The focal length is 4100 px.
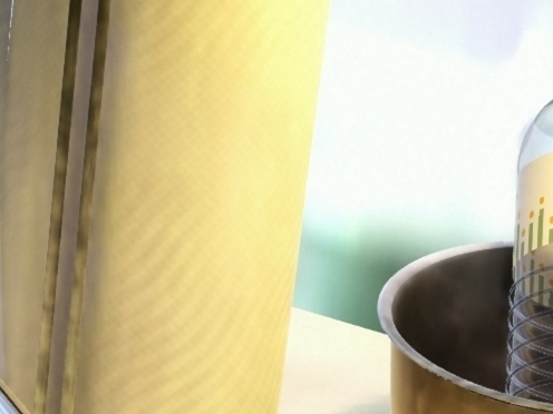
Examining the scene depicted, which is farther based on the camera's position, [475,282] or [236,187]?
[475,282]

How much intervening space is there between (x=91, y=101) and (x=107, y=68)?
18 mm

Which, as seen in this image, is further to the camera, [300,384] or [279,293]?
[300,384]

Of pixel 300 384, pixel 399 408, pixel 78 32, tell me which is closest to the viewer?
pixel 78 32

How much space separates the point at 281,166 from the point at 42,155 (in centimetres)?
8.6

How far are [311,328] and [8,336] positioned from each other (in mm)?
242

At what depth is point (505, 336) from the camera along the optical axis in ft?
5.332

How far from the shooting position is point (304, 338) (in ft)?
5.640

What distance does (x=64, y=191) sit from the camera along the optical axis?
146.0 centimetres

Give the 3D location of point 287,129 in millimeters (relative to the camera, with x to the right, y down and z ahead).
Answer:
(4, -28, 1481)

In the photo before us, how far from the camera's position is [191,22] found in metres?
1.443

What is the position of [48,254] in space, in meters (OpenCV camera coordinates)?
(-0.082, 0.017, 1.469)

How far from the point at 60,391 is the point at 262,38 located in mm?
155

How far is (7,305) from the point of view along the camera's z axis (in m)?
1.514

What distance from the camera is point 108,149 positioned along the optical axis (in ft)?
4.803

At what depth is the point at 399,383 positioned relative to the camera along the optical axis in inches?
60.56

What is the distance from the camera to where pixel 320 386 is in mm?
1677

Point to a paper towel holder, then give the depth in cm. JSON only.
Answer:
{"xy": [69, 90], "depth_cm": 144.4}
